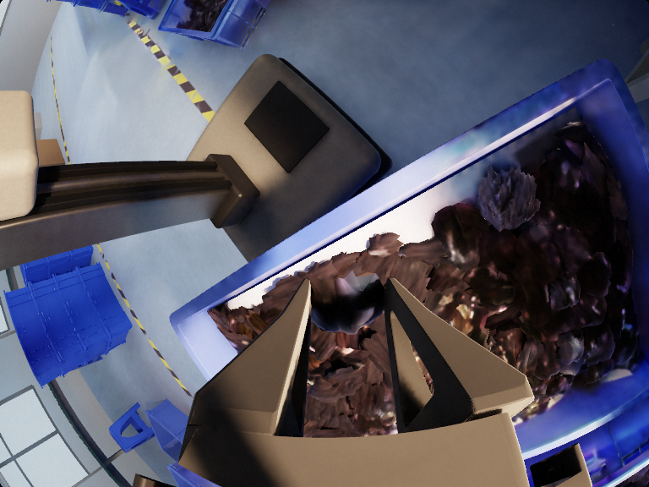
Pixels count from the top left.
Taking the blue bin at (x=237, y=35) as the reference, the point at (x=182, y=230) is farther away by 37.5 cm.
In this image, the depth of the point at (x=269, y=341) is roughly 7.2 cm.
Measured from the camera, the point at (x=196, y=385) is 141.5 cm away.
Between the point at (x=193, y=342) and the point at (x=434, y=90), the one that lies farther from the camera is the point at (x=434, y=90).
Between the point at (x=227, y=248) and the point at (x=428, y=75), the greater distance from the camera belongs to the point at (x=227, y=248).
